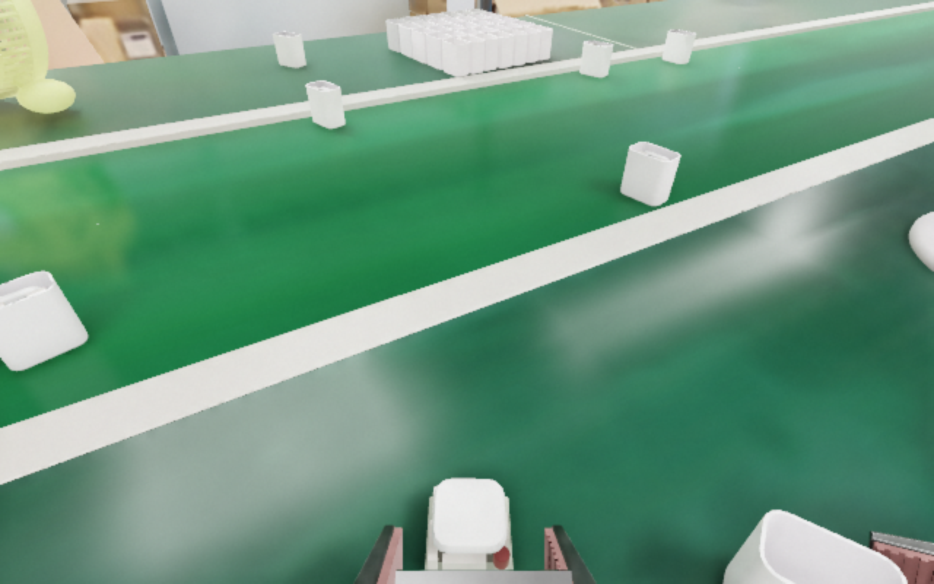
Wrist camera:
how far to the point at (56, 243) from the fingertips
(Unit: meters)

Looks like 0.437 meters.

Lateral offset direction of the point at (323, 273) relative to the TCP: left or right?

Left for the point at (323, 273).

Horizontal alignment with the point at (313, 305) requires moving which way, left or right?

The point at (313, 305)? left.

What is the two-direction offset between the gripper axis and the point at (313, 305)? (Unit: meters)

It's 0.113 meters left and 0.093 meters up in the gripper's frame.

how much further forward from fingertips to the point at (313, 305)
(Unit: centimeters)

Around 16.0 centimeters forward.

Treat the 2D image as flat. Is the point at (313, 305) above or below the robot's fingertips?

In the 2D image, the point at (313, 305) is above the robot's fingertips.

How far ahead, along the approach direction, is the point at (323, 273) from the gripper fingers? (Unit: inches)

Around 7.4 inches to go.

